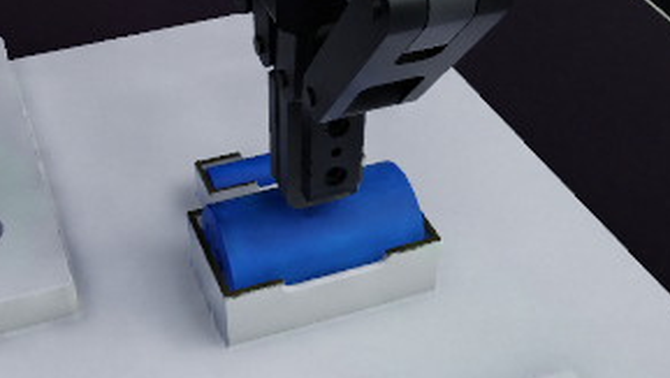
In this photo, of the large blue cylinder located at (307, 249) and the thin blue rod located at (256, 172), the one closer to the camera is the large blue cylinder.
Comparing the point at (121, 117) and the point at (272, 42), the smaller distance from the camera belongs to the point at (272, 42).
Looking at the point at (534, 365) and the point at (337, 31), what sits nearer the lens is the point at (337, 31).
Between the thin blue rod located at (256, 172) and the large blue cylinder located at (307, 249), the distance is 5.3 centimetres.
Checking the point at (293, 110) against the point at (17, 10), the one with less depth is the point at (293, 110).
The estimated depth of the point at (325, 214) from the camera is 27.1 centimetres.
